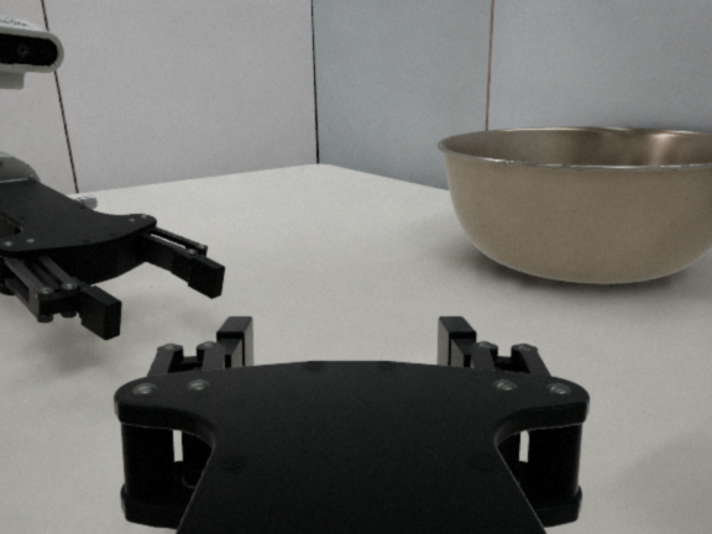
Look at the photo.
Q: Assess if the metal bowl at column 572, row 182 is at a larger distance from the camera than pixel column 99, row 502. Yes or no?
A: yes
Q: Estimate the camera's range to pixel column 423, row 94. Reply in plain English.
A: Depth: 73.6cm.
Q: Is the camera more than 88cm away from pixel column 189, row 224? Yes or no?
A: no
